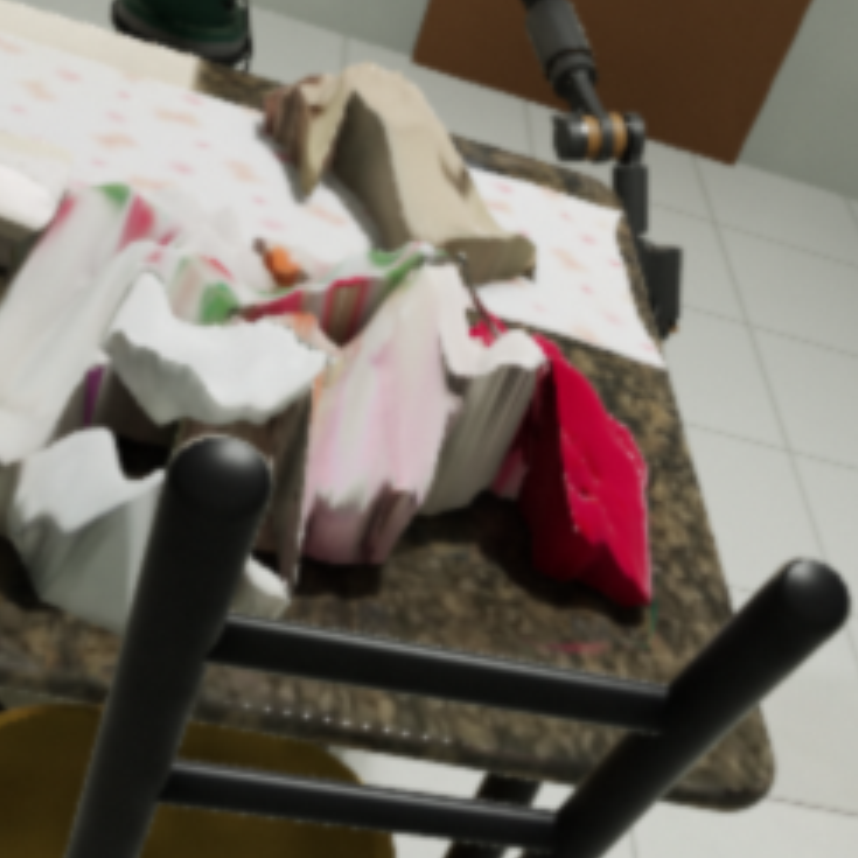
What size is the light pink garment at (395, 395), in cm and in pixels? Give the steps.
Real span ≈ 17.1 cm
Edge pixels: (324, 560), (441, 291)
Apparent span = √((441 - 324)² + (560 - 291)²) = 293 px
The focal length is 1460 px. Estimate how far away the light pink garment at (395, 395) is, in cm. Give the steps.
Distance from the camera = focal length × real span / apparent span = 1460 × 17.1 / 293 = 85.2 cm
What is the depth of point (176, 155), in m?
1.134
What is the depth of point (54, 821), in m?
0.981
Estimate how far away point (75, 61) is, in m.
1.191
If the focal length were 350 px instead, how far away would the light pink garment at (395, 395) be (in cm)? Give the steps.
Distance from the camera = focal length × real span / apparent span = 350 × 17.1 / 293 = 20.4 cm
